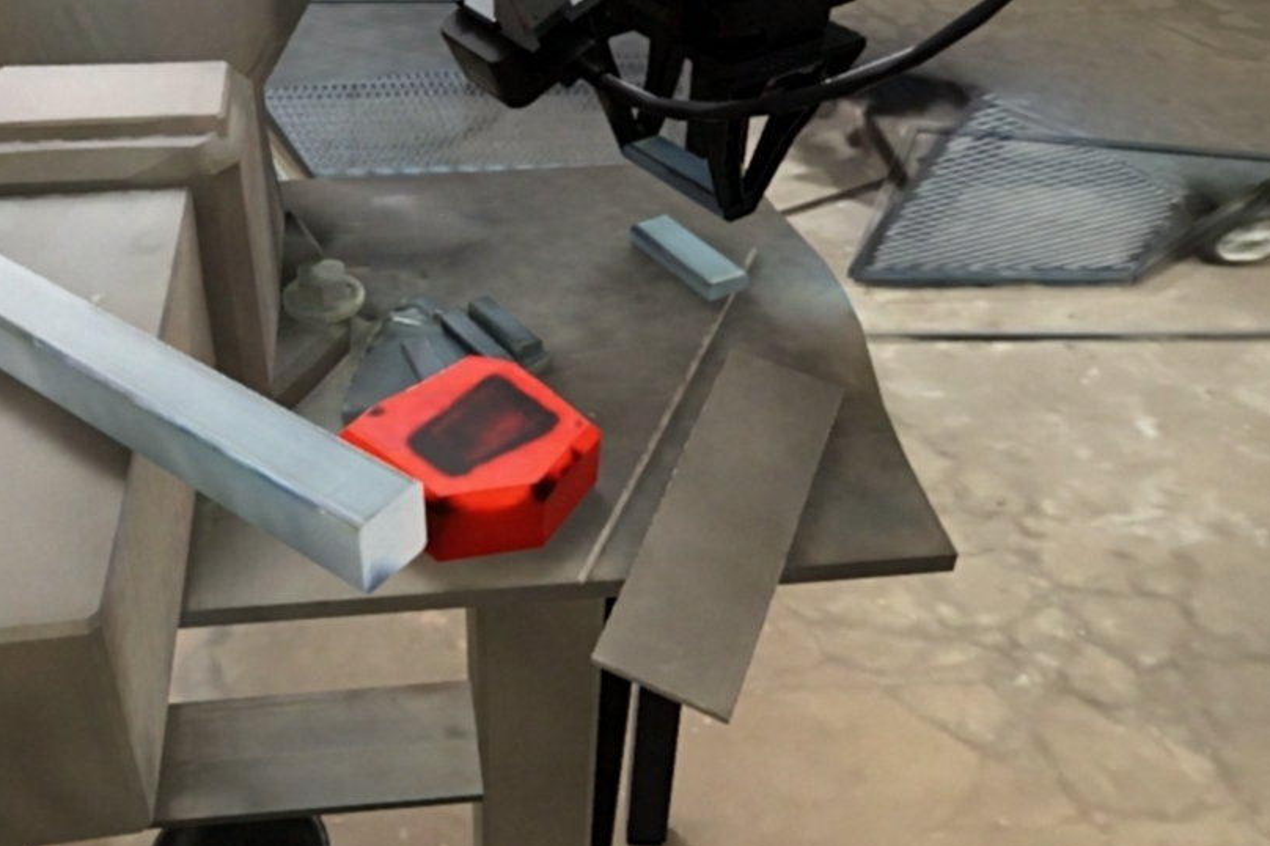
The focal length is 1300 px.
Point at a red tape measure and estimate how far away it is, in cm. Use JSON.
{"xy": [513, 430], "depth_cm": 42.5}
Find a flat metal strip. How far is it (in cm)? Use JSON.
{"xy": [723, 522], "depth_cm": 42.5}
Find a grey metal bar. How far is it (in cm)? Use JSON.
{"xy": [335, 492], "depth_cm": 26.1}
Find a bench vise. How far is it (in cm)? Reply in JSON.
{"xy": [113, 21], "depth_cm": 44.3}
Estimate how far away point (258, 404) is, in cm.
28.4
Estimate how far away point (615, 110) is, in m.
0.541
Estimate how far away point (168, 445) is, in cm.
28.8
